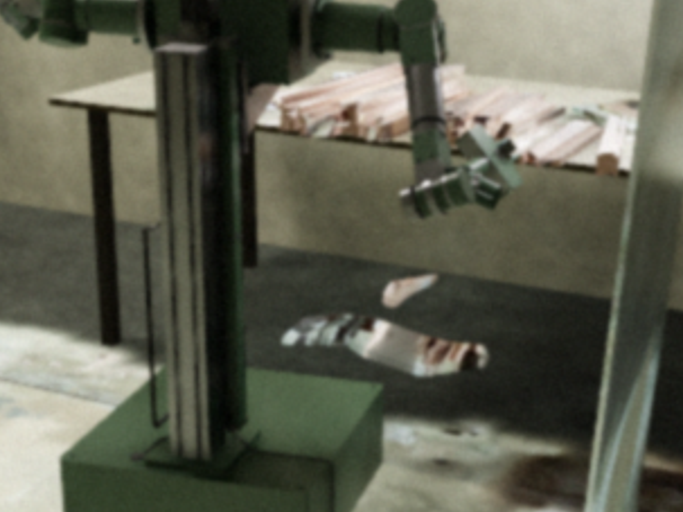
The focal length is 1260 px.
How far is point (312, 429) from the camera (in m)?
2.60
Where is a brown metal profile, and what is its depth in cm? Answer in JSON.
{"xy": [596, 136], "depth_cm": 304.4}
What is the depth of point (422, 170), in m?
2.16
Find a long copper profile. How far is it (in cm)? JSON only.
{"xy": [611, 159], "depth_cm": 274.6}
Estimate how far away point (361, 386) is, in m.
2.81
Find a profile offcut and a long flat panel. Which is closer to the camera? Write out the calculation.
Profile offcut: pixel (429, 362), depth ≈ 312.6 cm
Long flat panel: pixel (672, 116), depth ≈ 222.1 cm
Comparison: 222.1 < 312.6
Closer to the camera: long flat panel
